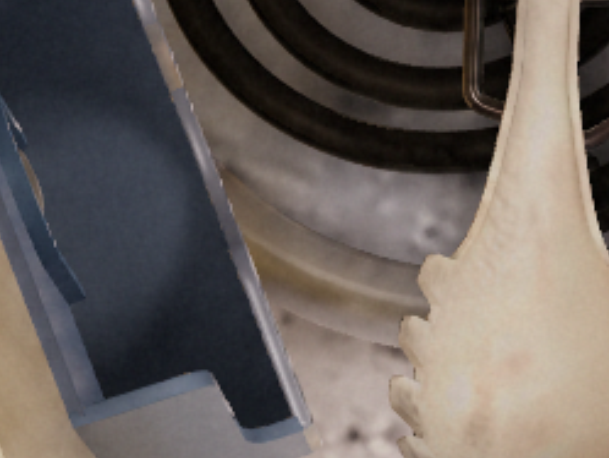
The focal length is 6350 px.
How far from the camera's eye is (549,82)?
0.935 metres

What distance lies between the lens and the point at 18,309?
0.667 m

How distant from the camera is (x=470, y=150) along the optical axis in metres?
0.977

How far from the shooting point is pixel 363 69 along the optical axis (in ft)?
3.213

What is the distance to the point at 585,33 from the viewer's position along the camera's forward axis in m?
0.978

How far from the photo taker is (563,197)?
0.933 meters

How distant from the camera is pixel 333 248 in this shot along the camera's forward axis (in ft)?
3.220
